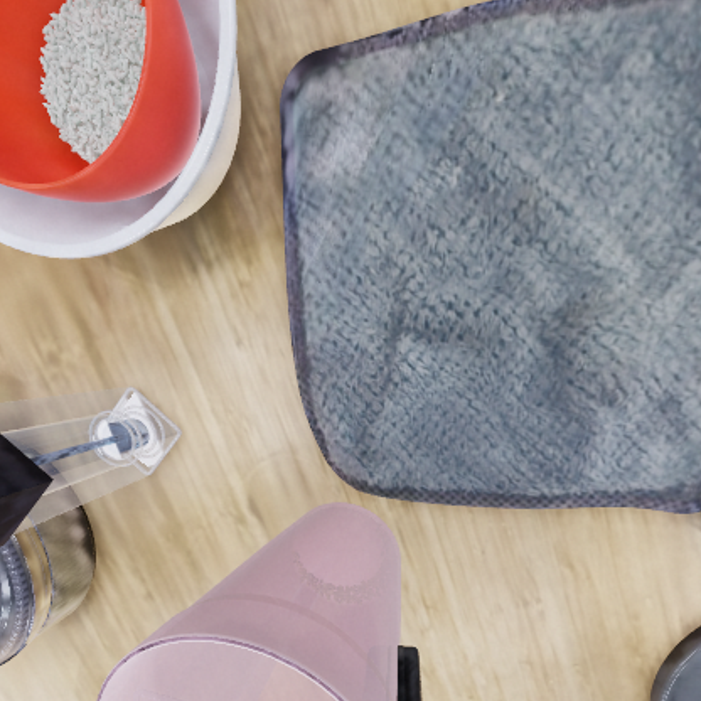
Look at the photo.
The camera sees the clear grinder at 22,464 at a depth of 13.9 centimetres.
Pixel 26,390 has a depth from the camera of 24.1 centimetres.
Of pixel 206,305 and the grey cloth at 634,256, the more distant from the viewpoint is pixel 206,305.
